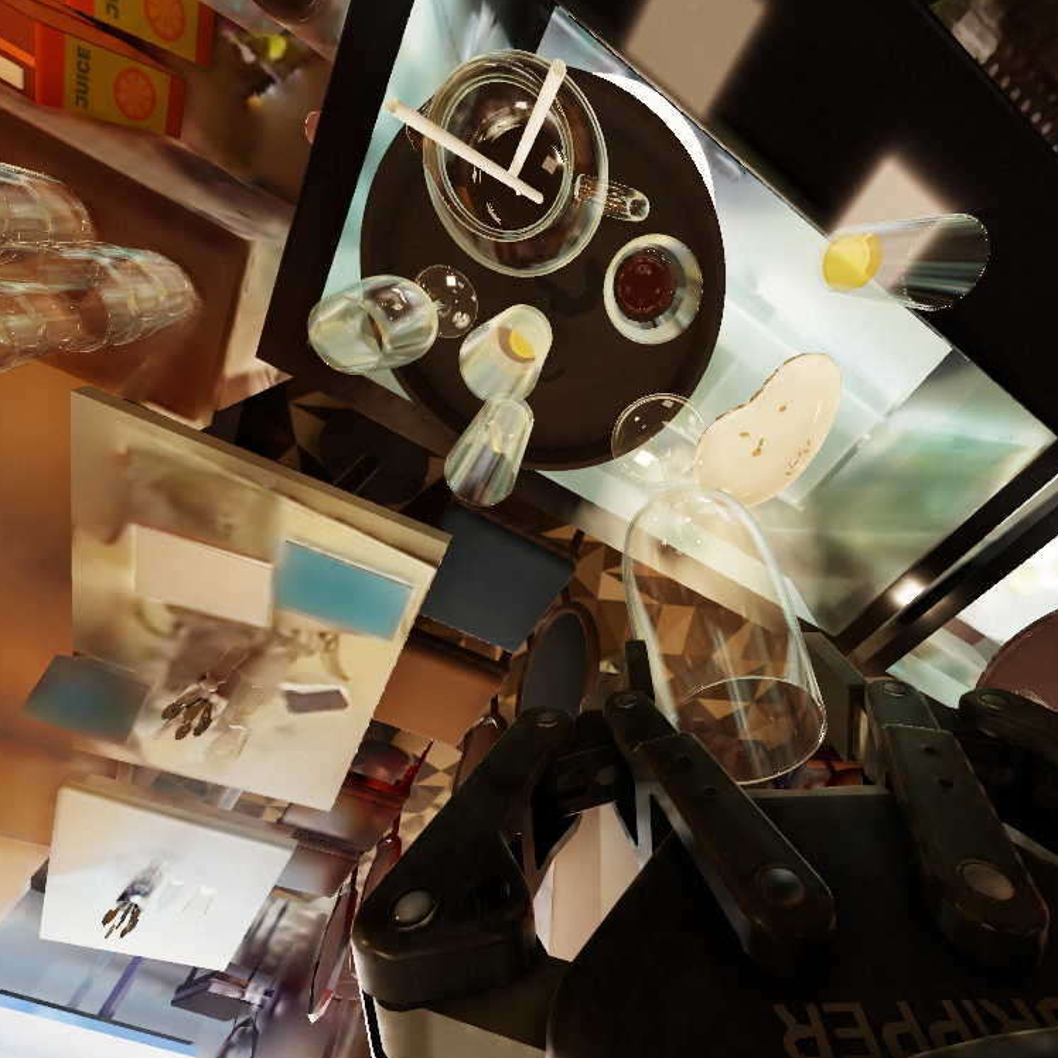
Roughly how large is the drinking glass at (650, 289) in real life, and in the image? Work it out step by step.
Actual size ≈ 8.9 cm
Edge pixels: (604, 289), (702, 289)
Size in pixels = 702 - 604 = 98 px
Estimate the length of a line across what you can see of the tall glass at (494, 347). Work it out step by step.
Actual size ≈ 5.8 cm
Edge pixels: (466, 337), (541, 366)
Size in pixels = √((541 - 466)² + (366 - 337)²) = 80 px
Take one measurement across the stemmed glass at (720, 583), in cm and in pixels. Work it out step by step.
Actual size ≈ 5.4 cm
Edge pixels: (628, 614), (779, 564)
Size in pixels = √((779 - 628)² + (614 - 564)²) = 159 px
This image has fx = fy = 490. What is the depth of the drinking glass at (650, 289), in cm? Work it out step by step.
Depth = focal length × actual size / size in pixels = 490 × 8.9 / 98 = 44.5 cm
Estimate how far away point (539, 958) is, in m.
0.068
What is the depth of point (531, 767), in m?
0.095
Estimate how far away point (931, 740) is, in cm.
8.8
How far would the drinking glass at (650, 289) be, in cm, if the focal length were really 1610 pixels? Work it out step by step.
Depth = focal length × actual size / size in pixels = 1610 × 8.9 / 98 = 146.2 cm
